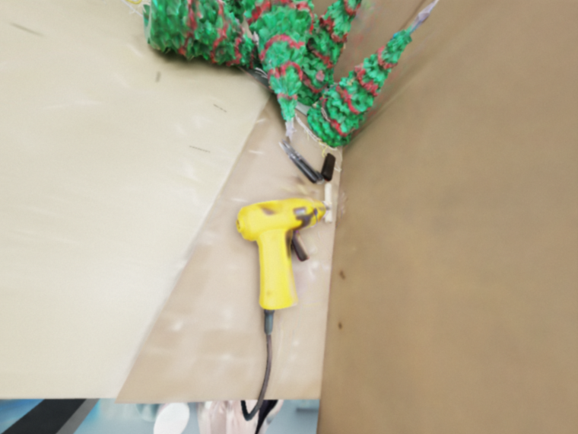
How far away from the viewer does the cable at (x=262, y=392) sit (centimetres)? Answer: 15.4 centimetres
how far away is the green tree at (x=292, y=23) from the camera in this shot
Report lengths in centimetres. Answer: 23.3 centimetres
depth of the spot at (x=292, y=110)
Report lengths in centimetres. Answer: 27.2 centimetres
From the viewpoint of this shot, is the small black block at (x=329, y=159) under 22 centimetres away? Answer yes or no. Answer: No
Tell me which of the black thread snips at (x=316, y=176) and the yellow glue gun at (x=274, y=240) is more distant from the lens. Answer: The black thread snips
